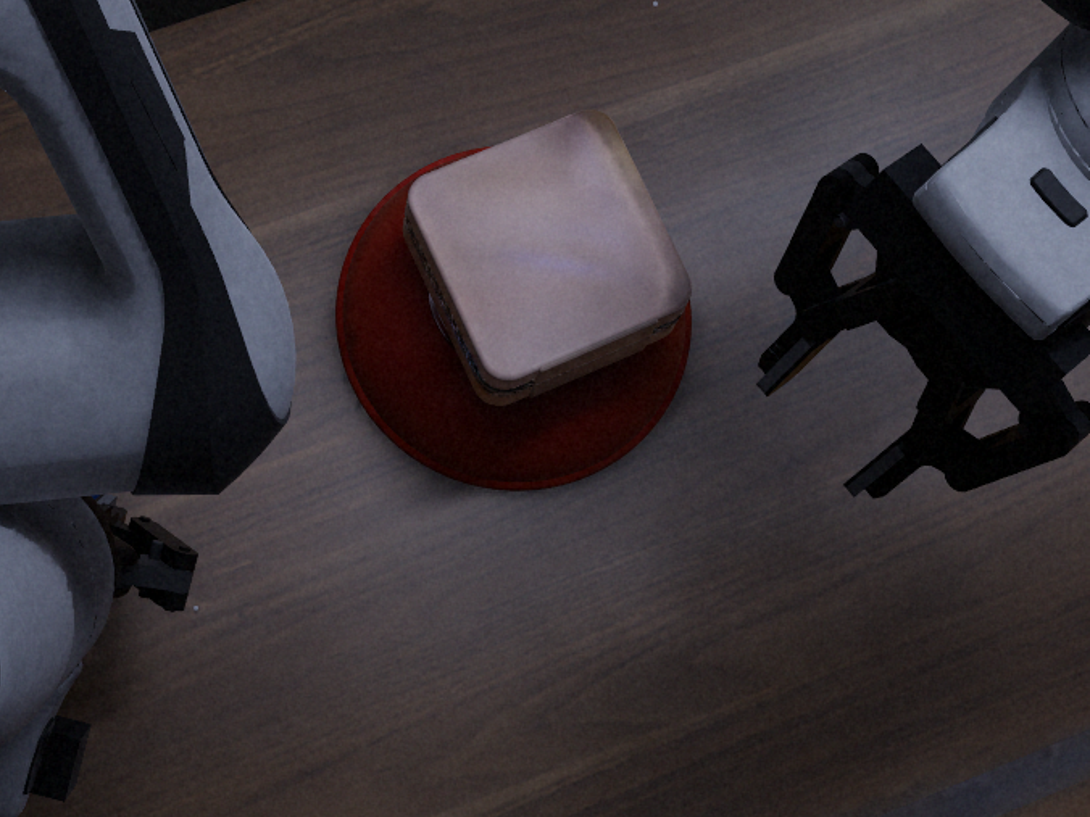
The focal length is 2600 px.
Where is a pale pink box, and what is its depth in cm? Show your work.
Pixel: (569, 271)
Opposite edges: (495, 145), (598, 368)
Span in the image = sqrt((598 - 495)^2 + (368 - 145)^2) = 246 px
Physical span ≈ 10.6 cm
Depth = focal length * physical span / span in the image = 2600 * 10.6 / 246 = 112.0 cm
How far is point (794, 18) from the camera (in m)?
1.257
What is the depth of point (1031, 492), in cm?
119.9
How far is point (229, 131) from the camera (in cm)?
122.1
